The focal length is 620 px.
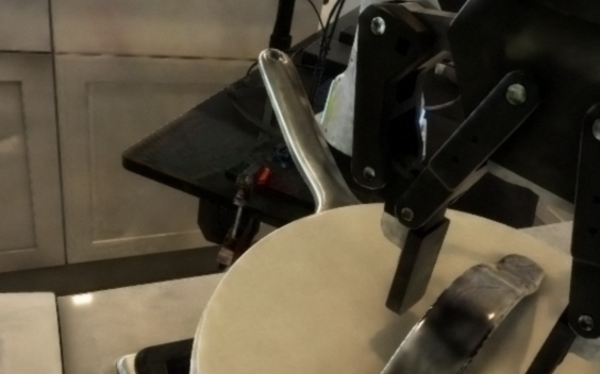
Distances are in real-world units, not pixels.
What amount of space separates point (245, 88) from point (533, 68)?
1.054m

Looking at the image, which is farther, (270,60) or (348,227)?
(270,60)

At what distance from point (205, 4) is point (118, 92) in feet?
0.906

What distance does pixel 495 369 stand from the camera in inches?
8.89

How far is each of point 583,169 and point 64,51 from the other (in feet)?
4.395

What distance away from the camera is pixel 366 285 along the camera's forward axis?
258 millimetres

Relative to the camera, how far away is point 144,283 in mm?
1819

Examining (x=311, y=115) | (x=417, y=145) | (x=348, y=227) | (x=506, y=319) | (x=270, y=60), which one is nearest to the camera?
(x=417, y=145)

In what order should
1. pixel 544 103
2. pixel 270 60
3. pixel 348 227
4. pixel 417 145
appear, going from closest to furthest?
pixel 544 103 → pixel 417 145 → pixel 348 227 → pixel 270 60

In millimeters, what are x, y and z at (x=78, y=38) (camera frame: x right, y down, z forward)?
(-444, -297, 1346)

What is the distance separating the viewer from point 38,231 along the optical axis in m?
1.557

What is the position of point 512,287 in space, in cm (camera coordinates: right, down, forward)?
(8.2, 3.9, 22.9)

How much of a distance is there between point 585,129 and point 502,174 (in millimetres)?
33

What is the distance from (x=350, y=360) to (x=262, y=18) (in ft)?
4.369

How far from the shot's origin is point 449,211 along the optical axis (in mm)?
314

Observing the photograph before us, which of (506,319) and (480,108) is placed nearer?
(480,108)

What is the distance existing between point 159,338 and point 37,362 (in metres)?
0.076

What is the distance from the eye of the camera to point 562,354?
0.186 meters

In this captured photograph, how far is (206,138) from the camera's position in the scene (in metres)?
1.010

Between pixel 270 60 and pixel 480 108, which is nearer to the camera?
pixel 480 108

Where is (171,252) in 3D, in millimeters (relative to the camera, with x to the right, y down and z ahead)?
(-361, 191, 1807)

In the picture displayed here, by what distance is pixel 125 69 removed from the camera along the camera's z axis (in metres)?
1.418

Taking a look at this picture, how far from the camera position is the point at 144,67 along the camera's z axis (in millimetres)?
1431
